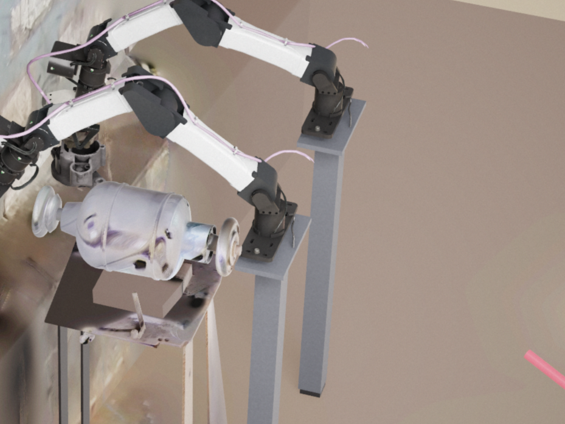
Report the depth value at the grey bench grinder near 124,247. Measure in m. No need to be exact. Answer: Approx. 4.3 metres.
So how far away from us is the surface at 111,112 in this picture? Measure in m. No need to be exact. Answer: Approx. 4.4 metres.
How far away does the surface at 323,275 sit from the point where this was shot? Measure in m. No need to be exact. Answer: Approx. 5.2 metres.
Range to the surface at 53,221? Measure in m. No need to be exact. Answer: Approx. 4.4 metres.
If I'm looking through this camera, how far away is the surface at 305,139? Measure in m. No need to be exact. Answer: Approx. 4.9 metres.
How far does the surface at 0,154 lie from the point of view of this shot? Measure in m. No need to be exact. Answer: Approx. 4.5 metres.
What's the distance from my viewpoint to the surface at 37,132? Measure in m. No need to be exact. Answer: Approx. 4.5 metres.
